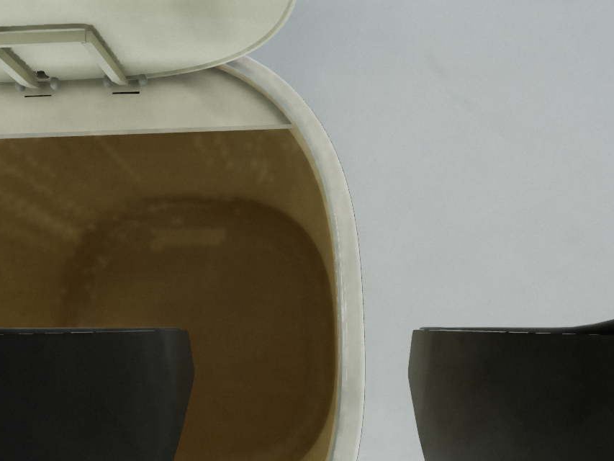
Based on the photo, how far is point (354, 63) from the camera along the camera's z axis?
0.958 feet

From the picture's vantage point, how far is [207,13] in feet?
0.388

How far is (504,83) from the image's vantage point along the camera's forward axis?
286mm

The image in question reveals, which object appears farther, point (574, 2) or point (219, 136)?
point (574, 2)

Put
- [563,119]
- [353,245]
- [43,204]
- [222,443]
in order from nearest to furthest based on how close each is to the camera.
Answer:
[353,245] → [43,204] → [222,443] → [563,119]

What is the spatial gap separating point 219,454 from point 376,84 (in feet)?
0.610

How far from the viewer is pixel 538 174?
27.5cm

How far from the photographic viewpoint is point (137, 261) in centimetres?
27.4

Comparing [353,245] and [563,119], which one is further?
[563,119]

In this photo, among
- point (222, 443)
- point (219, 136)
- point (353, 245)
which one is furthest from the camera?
point (222, 443)

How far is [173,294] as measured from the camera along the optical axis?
27.0cm

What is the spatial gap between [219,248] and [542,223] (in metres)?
0.149

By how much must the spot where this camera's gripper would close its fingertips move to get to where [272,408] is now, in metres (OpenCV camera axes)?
(-0.014, 0.055, 0.146)

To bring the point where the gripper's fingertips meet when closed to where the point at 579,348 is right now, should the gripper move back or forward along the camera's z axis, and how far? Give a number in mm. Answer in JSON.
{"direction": "back", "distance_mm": 66}

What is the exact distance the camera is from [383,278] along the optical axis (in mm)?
268

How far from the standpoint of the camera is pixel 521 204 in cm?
27.2

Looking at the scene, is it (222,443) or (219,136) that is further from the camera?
(222,443)

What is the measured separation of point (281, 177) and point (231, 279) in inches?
2.77

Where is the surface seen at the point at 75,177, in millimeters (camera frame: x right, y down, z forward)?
(-91, -21, 232)

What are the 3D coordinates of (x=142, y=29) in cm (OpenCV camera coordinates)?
(-3.5, -4.3, 12.6)

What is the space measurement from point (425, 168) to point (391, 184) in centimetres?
1.8

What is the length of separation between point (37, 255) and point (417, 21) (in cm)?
20.8

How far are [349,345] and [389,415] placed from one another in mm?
143

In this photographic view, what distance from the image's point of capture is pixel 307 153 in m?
0.144

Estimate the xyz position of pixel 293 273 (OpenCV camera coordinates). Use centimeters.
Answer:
(-0.6, 2.0, 26.9)

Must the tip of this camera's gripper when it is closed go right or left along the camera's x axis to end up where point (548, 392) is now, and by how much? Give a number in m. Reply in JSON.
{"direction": "right", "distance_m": 0.022}

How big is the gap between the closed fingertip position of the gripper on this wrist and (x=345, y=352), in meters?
0.016
